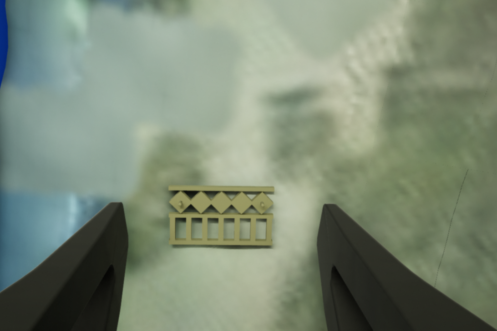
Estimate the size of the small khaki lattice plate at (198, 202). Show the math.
True size ~ 2.8 cm
Edge pixels: (168, 214), (273, 215)
Size in pixels = sqrt((273 - 168)**2 + (215 - 214)**2) = 105 px
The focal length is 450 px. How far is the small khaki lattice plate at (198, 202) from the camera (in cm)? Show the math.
Depth = focal length * true size / size in pixels = 450 * 2.8 / 105 = 12.0 cm
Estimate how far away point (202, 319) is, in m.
0.13
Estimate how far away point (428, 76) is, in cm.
11.6
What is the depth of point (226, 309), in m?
0.13
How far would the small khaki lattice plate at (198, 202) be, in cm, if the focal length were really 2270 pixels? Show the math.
Depth = focal length * true size / size in pixels = 2270 * 2.8 / 105 = 60.5 cm
